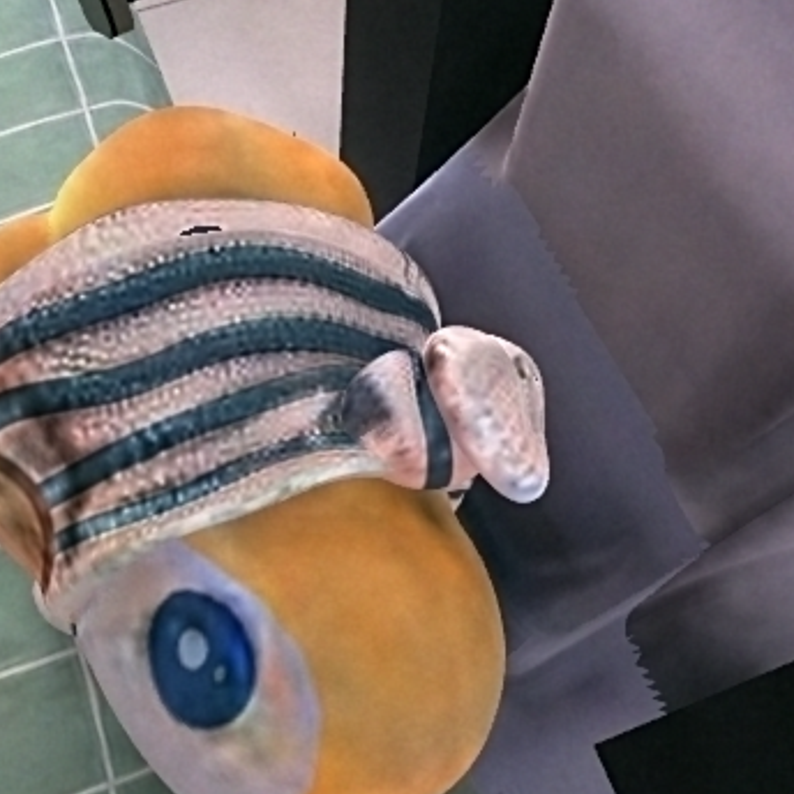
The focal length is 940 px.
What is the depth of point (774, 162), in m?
0.32
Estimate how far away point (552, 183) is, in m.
0.45
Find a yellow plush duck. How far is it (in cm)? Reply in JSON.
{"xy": [231, 407], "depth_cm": 18.7}
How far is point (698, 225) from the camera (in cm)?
35.9
